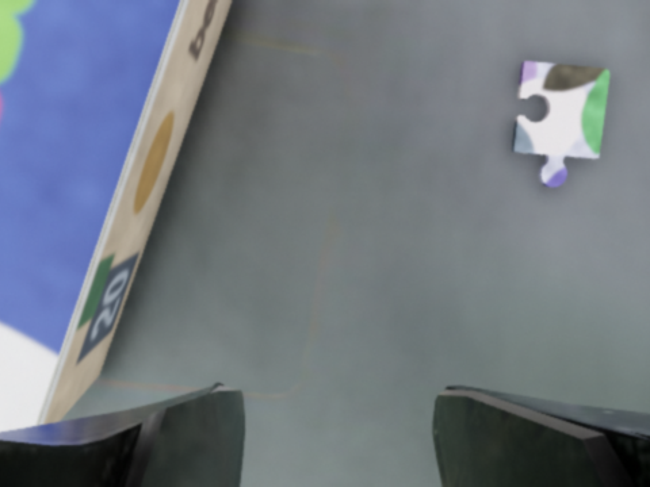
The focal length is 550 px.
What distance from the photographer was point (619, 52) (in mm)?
189

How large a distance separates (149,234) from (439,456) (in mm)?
121

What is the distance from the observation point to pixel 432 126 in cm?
18.7

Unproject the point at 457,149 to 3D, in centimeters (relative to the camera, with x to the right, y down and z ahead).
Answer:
(4.5, -3.2, 18.9)

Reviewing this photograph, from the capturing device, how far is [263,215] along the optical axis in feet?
0.611

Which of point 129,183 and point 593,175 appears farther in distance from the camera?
point 593,175

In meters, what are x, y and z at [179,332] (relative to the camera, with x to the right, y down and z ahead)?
(-0.050, 0.031, 0.189)

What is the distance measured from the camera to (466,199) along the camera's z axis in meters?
0.191

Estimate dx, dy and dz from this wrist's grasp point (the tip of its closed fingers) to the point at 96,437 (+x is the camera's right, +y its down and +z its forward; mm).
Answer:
(-21, -9, -57)

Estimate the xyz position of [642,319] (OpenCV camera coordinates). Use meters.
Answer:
(0.115, 0.028, 0.203)

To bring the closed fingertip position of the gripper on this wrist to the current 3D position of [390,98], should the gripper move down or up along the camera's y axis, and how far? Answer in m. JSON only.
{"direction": "up", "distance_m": 0.074}

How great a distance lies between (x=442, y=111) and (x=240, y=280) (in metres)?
0.089

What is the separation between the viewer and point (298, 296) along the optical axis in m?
0.191

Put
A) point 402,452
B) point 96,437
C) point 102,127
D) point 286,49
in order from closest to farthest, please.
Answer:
point 96,437 < point 102,127 < point 286,49 < point 402,452

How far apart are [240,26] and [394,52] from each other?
0.051 metres

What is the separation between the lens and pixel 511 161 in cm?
19.1

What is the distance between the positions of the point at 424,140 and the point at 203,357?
106mm

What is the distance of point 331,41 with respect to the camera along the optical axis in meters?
0.180

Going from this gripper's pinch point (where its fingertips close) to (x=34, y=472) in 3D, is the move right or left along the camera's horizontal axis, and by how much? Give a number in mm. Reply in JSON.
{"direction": "left", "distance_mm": 20}

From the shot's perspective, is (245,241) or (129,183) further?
(245,241)

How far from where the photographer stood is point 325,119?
18.4cm

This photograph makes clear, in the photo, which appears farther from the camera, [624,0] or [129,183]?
[624,0]

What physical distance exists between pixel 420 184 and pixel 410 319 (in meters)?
0.048

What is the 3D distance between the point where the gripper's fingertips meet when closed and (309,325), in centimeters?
9.0

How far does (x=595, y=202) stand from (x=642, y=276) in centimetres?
3.3

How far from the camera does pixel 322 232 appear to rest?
0.619ft

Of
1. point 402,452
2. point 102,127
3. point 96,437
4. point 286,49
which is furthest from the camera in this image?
point 402,452
